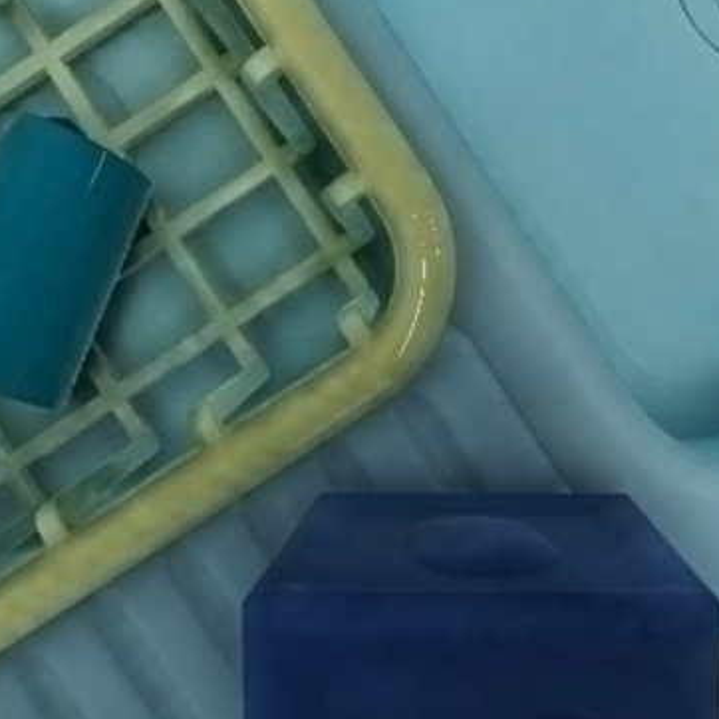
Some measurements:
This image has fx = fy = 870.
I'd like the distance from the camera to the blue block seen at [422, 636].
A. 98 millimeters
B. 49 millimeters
A
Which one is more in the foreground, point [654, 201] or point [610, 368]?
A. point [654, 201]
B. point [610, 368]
B
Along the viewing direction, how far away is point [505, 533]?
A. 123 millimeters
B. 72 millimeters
A
